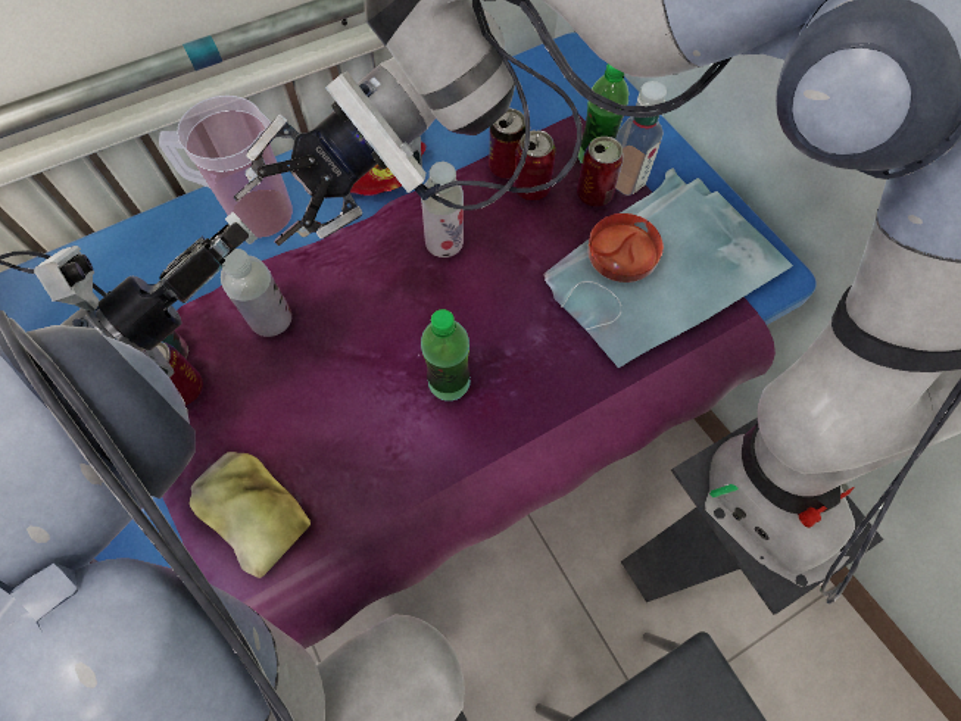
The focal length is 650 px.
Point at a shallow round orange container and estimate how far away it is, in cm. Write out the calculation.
Location: (611, 244)
Edges: (589, 247), (663, 247)
Size in pixels = 663 − 589 = 74 px
Physical size ≈ 12.1 cm
Depth = focal length × physical size ÷ size in pixels = 650 × 12.1 ÷ 74 = 106.3 cm
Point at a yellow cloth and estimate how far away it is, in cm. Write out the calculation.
Location: (261, 537)
Edges: (207, 468), (285, 552)
Size in pixels = √((285 − 207)² + (552 − 468)²) = 115 px
Physical size ≈ 16.5 cm
Depth = focal length × physical size ÷ size in pixels = 650 × 16.5 ÷ 115 = 93.3 cm
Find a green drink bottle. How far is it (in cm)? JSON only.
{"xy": [455, 373], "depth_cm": 90.5}
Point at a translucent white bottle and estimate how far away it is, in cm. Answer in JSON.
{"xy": [264, 306], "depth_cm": 95.6}
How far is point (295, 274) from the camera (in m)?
1.086
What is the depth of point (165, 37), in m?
1.010
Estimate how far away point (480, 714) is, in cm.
147.8
